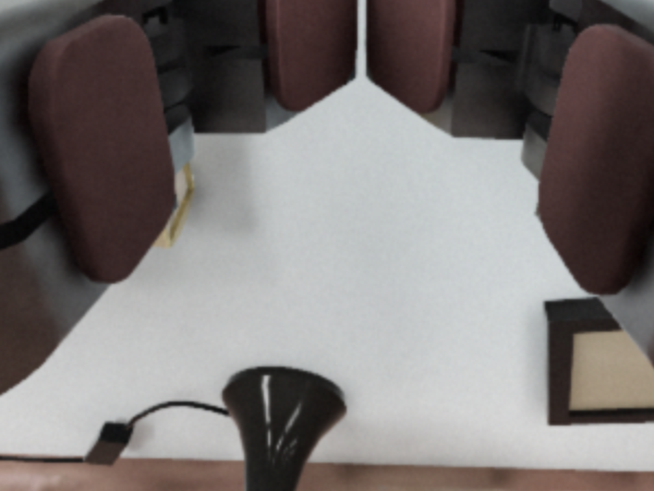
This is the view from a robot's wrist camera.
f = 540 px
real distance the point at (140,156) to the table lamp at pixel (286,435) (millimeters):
394
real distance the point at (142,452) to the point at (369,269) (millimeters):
420
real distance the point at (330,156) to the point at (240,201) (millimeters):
62
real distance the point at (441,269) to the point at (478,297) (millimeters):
38
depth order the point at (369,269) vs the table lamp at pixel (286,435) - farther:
table lamp at pixel (286,435)
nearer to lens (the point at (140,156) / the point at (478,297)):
point at (140,156)
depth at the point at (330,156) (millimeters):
266
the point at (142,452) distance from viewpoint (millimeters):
624
